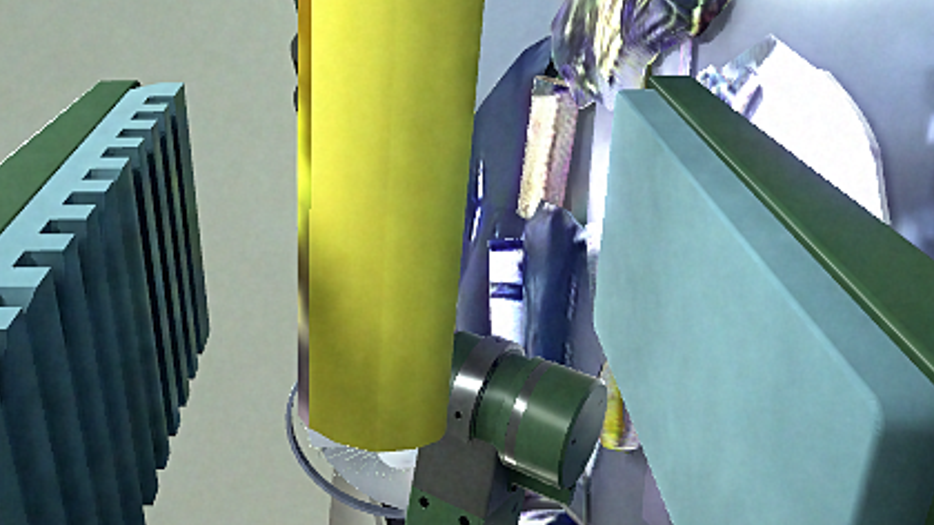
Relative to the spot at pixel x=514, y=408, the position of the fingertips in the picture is higher.
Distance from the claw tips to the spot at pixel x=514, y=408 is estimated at 41.8 centimetres.
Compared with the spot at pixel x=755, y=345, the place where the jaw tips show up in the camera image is higher.
